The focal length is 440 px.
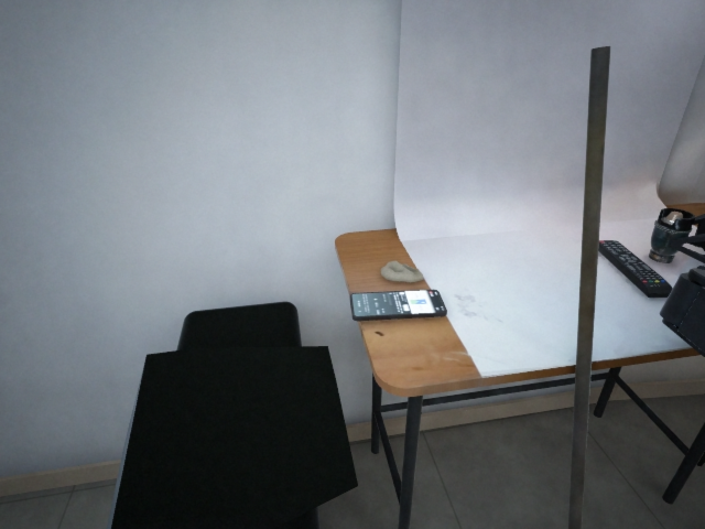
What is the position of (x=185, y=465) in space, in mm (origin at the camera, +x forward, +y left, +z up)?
(542, 205, -247)

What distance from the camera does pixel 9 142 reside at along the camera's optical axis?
822 mm

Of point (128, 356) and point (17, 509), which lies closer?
point (128, 356)

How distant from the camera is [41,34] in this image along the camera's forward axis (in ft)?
2.460

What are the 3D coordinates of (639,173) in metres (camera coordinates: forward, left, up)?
(1.097, -0.713, 0.226)

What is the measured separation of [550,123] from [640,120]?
0.752ft

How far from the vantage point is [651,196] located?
1.123 metres

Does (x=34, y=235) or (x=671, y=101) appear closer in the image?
(x=34, y=235)

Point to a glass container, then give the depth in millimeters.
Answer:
(663, 235), 864 millimeters

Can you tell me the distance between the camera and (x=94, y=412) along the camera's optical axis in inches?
46.08

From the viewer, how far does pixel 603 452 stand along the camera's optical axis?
1351 mm

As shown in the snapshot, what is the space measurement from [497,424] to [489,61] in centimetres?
110.0

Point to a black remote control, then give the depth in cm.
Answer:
[642, 277], 81.4 cm

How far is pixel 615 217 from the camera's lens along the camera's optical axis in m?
1.083

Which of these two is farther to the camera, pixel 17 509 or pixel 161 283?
pixel 17 509

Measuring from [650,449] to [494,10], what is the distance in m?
1.338

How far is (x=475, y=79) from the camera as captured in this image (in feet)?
2.996

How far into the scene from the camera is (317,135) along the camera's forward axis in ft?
3.000

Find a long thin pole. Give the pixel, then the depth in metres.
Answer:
[576,497], 0.696 metres

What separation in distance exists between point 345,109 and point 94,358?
2.785 feet

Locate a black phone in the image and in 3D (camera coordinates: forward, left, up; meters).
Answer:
(359, 308), at (0.753, -0.012, -0.074)
